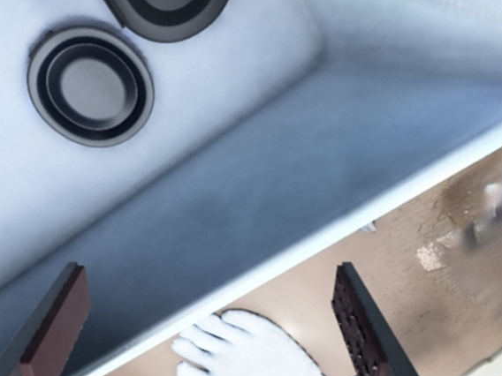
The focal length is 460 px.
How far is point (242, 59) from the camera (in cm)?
26.5
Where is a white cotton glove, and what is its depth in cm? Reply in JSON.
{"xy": [235, 373], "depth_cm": 44.9}
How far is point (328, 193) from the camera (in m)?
0.216
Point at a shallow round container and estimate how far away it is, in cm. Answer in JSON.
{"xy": [83, 69], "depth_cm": 24.7}
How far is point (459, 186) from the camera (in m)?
0.369
